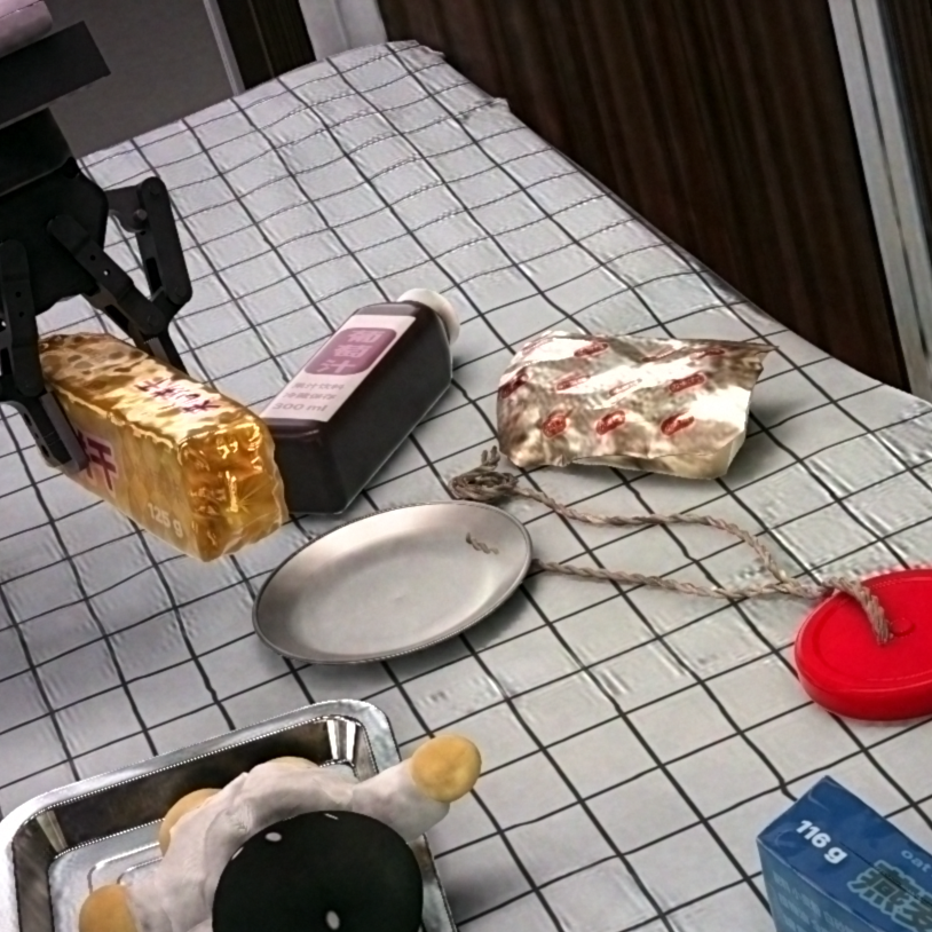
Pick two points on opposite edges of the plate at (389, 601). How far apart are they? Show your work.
Real size ≈ 13.4 cm
Opposite edges: (254, 628), (530, 536)
Size in pixels = √((530 - 254)² + (628 - 536)²) = 291 px
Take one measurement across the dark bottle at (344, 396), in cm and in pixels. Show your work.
Real size ≈ 6.3 cm
Opposite edges: (306, 362), (398, 445)
Size in pixels = √((398 - 306)² + (445 - 362)²) = 124 px
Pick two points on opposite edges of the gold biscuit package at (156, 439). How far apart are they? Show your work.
Real size ≈ 6.9 cm
Opposite edges: (115, 507), (194, 379)
Size in pixels = √((194 - 115)² + (507 - 379)²) = 150 px
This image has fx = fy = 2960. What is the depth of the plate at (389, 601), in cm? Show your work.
Distance = focal length × real size / size in pixels = 2960 × 13.4 / 291 = 136.3 cm
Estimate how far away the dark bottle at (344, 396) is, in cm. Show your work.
Distance = focal length × real size / size in pixels = 2960 × 6.3 / 124 = 150.4 cm
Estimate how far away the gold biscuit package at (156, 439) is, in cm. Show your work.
Distance = focal length × real size / size in pixels = 2960 × 6.9 / 150 = 136.2 cm
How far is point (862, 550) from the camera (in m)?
1.331
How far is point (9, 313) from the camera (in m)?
1.303
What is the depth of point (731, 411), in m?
1.402
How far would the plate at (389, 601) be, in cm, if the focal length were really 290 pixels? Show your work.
Distance = focal length × real size / size in pixels = 290 × 13.4 / 291 = 13.4 cm
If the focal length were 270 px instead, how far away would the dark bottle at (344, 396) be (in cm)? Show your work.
Distance = focal length × real size / size in pixels = 270 × 6.3 / 124 = 13.7 cm
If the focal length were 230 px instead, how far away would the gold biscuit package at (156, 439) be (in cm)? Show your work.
Distance = focal length × real size / size in pixels = 230 × 6.9 / 150 = 10.6 cm
